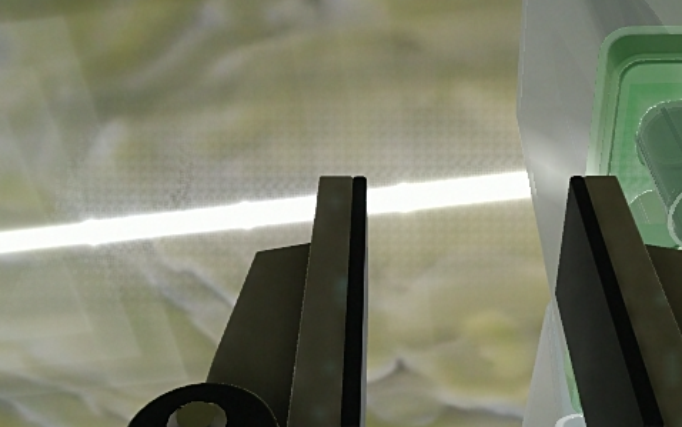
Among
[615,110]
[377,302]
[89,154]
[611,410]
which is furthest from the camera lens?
[377,302]

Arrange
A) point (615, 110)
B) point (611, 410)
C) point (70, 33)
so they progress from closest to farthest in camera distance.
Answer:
point (611, 410) → point (615, 110) → point (70, 33)

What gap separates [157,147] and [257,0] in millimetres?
65

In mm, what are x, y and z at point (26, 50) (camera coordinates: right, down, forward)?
(-100, -52, 304)

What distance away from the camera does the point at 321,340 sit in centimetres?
8.0

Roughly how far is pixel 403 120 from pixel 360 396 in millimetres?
243

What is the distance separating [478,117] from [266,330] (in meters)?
0.24

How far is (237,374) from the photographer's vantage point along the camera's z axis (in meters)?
0.08

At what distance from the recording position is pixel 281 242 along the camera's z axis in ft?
1.13

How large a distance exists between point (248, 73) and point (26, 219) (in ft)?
0.34

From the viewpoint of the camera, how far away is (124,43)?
11.87 inches

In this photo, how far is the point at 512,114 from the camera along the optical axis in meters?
0.31

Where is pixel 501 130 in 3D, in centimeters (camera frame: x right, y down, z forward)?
(5.4, -2.8, 31.4)

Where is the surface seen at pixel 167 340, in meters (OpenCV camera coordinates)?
(-0.068, 0.050, 0.375)

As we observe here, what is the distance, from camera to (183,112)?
1.034 feet

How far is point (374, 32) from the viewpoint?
0.30 meters

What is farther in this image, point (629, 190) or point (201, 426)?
point (629, 190)

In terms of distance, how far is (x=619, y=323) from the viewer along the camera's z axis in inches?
3.19

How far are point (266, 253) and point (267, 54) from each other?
214 millimetres

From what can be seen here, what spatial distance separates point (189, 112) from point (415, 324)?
0.12 m

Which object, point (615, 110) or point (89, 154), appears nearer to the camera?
point (615, 110)

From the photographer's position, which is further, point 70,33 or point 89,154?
point 89,154

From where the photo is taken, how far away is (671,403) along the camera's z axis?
7.3 centimetres
